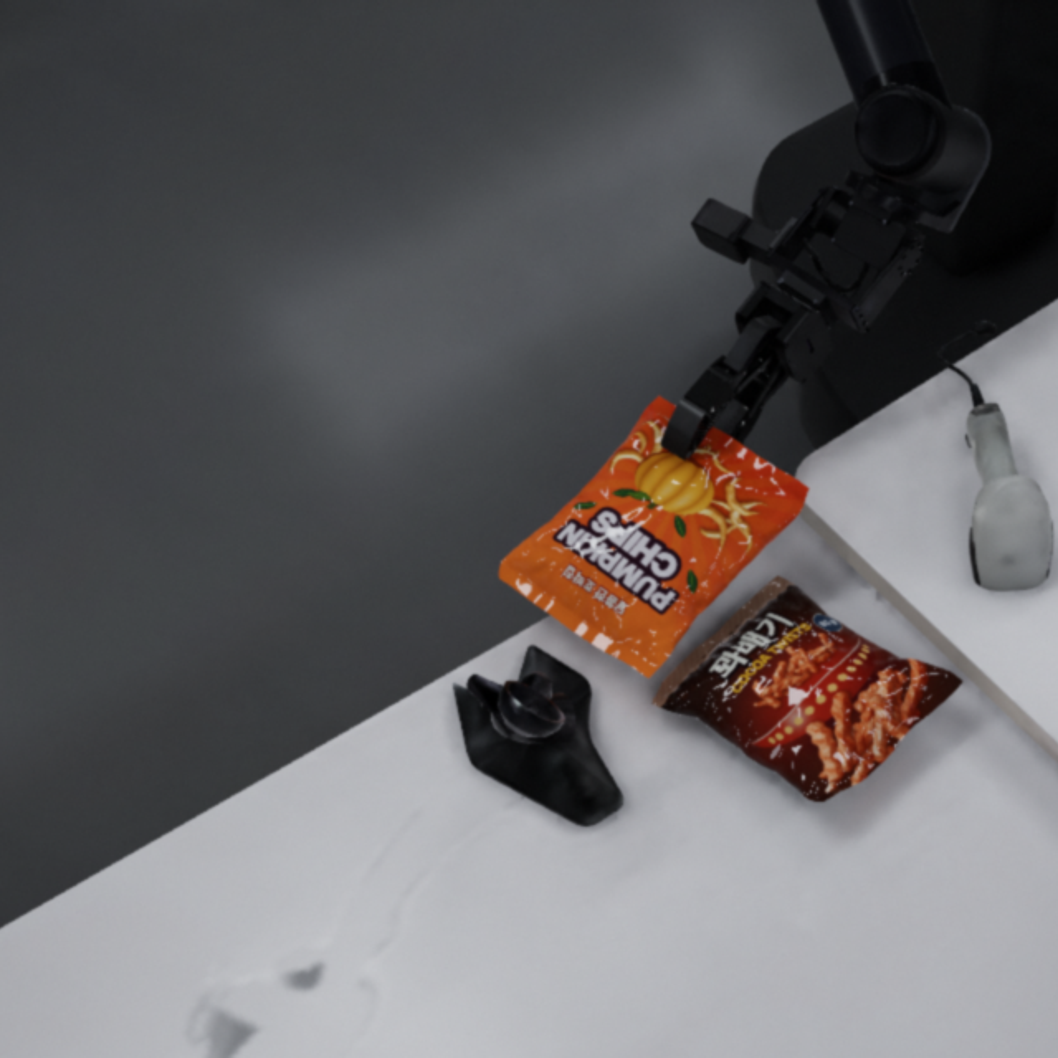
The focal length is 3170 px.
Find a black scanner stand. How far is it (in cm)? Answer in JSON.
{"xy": [501, 733], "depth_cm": 251.9}
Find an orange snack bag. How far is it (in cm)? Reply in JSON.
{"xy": [620, 597], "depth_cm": 258.4}
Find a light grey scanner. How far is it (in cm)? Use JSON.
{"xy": [1000, 506], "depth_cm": 258.6}
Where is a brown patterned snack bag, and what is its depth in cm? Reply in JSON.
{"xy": [754, 673], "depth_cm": 255.6}
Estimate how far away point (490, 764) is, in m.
2.562
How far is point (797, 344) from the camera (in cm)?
264.4
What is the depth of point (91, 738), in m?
3.462
